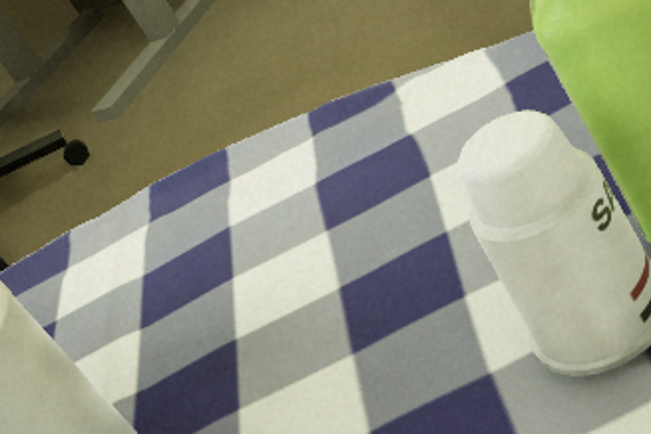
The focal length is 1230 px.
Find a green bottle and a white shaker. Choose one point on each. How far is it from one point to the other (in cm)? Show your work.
Green bottle: at (600, 62), depth: about 34.3 cm
White shaker: at (572, 317), depth: about 34.1 cm
Difference across the image: about 7.1 cm
Depth difference = 34.3 - 34.1 = 0.2 cm
Total distance = sqrt(difference across the image^2 + depth difference^2) = sqrt(7.1^2 + 0.2^2) = 7.1 cm
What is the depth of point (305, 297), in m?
0.454
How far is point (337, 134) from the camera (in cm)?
54.8
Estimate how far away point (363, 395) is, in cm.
39.2
